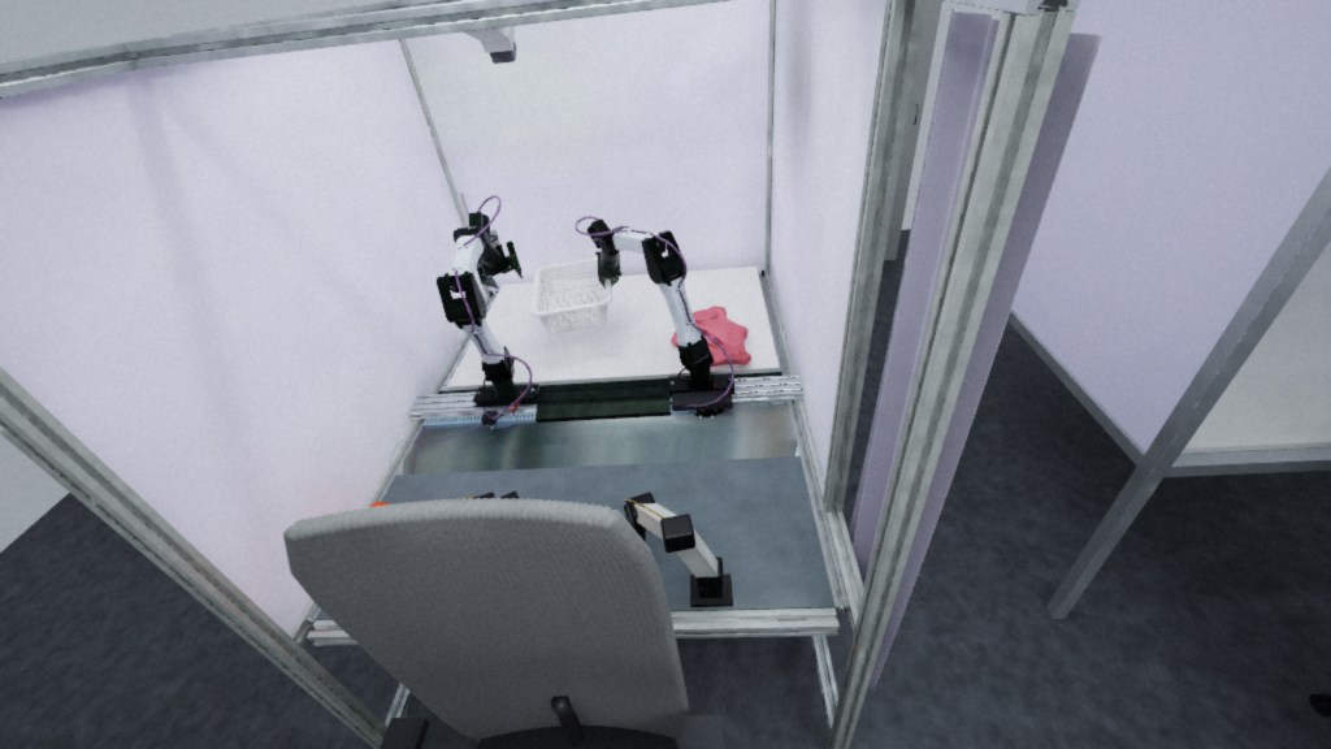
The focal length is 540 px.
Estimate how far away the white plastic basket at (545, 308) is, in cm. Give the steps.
Real span ≈ 27.0 cm
Edge pixels: (531, 303), (612, 289)
Span in pixels = sqrt((612 - 531)^2 + (303 - 289)^2) = 82 px
Depth = focal length * real span / span in pixels = 540 * 27.0 / 82 = 177.8 cm
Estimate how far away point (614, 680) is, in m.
1.008
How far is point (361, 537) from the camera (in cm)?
70.7
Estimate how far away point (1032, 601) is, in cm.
180.6
